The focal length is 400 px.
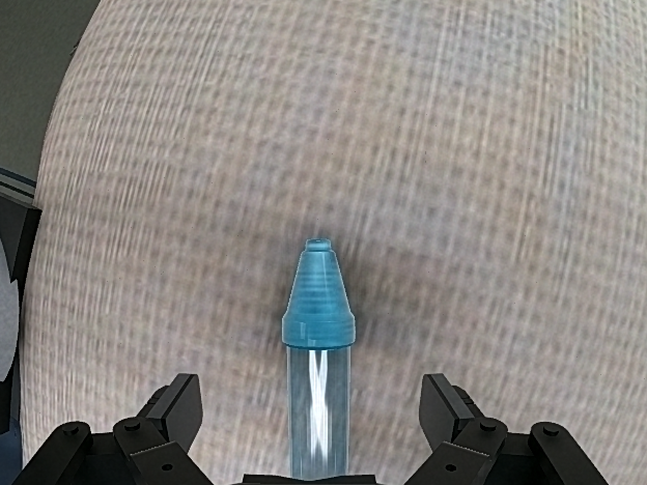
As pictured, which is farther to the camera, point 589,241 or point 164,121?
point 164,121

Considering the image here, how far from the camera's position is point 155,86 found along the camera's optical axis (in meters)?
0.206

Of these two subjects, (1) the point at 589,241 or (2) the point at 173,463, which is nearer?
(2) the point at 173,463

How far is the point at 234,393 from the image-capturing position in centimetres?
18.9

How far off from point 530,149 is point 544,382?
12.0 centimetres

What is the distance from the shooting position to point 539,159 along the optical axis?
0.181 metres

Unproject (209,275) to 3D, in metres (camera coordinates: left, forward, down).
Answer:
(0.057, 0.194, 0.016)

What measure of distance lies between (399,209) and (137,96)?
0.534ft

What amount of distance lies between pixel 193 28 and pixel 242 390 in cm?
20.9

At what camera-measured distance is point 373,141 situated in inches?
7.48

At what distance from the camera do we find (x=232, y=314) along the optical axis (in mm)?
191

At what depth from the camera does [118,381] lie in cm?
19.6

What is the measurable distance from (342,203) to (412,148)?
0.044 metres

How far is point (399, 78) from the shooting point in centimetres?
19.1

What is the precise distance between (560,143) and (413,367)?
0.141m

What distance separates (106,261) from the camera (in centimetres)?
20.1

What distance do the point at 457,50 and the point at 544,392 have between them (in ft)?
0.606

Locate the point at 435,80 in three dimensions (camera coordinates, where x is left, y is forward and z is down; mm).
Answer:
(-58, 189, -85)

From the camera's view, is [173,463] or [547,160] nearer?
[173,463]

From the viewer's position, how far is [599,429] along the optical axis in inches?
6.54

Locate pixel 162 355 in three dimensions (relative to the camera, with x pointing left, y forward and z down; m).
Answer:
(0.087, 0.194, 0.059)
